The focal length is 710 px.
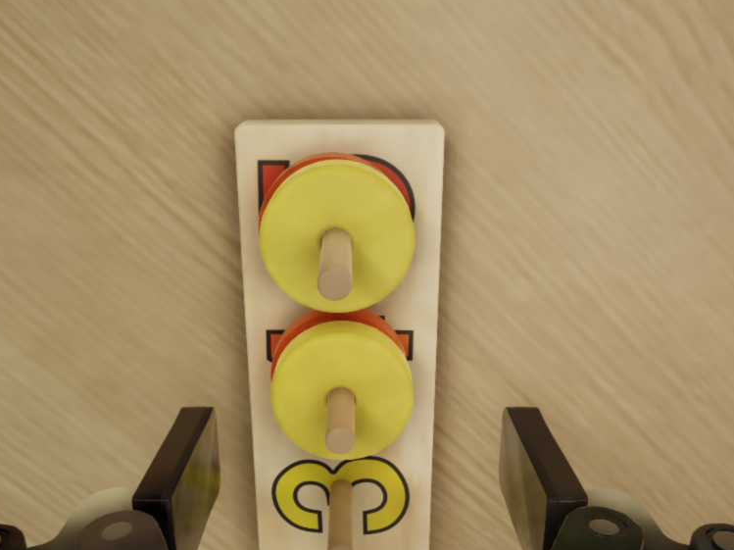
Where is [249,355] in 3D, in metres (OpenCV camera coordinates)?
(-0.033, 0.023, 0.199)

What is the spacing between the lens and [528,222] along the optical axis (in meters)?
0.201

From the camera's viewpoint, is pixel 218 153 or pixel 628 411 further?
pixel 628 411

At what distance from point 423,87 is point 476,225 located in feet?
0.136

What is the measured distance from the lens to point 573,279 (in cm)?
20.6

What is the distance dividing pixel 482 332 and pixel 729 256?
0.074 metres

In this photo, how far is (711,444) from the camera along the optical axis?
224mm

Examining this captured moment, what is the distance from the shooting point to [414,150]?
0.181 m

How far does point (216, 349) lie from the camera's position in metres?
0.213

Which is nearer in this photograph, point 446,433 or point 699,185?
point 699,185

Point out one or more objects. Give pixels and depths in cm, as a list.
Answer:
- yellow ring (329, 364): 17.7 cm

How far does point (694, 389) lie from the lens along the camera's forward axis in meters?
0.218

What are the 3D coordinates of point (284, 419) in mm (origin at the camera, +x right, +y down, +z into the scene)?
(-21, 37, 181)

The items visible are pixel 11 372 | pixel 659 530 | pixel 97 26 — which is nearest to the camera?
pixel 659 530

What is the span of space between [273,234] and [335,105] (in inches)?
1.80

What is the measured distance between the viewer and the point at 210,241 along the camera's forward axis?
0.202m

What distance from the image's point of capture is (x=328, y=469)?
211 mm

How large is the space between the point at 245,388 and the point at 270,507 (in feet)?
0.121
